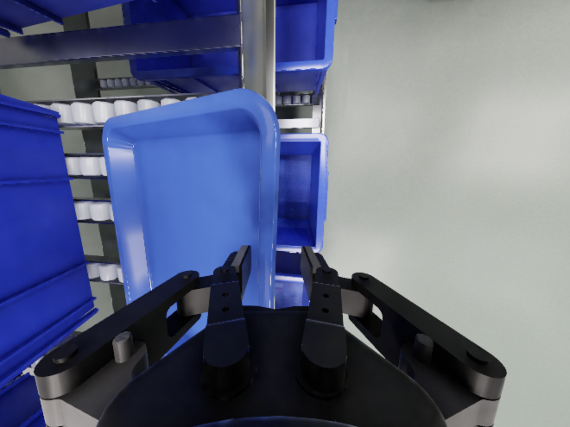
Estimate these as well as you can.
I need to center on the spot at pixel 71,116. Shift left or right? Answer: Looks like left.
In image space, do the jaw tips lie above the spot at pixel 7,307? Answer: Yes.
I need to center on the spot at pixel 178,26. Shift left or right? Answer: Looks like left.
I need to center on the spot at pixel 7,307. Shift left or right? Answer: Looks like left.
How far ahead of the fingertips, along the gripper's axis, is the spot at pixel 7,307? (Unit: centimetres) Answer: Looks like 7 centimetres.
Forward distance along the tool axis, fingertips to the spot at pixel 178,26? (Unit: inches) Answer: The spot at pixel 178,26 is 5 inches ahead.
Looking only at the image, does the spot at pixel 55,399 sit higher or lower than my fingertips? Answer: In the image, the spot at pixel 55,399 appears lower than the fingertips.
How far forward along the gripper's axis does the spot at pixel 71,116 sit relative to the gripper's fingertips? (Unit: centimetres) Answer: The spot at pixel 71,116: 16 centimetres.
